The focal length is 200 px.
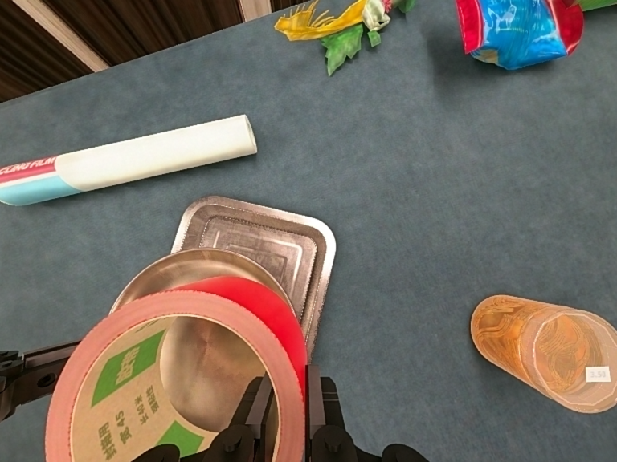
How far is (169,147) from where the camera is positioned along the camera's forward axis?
0.723 feet

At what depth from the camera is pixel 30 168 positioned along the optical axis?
0.216 meters

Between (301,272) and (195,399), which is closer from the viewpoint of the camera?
(195,399)

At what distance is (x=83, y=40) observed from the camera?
1.664ft

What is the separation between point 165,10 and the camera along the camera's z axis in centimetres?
41.4

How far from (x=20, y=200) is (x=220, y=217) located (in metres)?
0.226

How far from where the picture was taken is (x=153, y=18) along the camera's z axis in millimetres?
433

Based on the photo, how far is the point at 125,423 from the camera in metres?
0.092

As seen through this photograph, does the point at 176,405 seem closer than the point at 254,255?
Yes

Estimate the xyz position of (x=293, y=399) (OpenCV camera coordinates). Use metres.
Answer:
(-0.006, 0.065, 0.076)

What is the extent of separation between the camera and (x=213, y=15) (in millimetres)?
409

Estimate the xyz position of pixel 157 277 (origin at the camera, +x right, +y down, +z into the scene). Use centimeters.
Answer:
(-11.4, 3.6, 14.8)

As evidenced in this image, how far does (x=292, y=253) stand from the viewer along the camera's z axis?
24.5cm

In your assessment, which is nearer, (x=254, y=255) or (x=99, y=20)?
(x=254, y=255)

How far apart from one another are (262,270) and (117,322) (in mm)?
77

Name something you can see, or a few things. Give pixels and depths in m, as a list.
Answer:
- flower ornament [292, 26]: 0.237 m
- white roll [100, 159]: 0.218 m

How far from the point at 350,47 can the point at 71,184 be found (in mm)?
393

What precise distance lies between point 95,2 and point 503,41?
29.73 inches
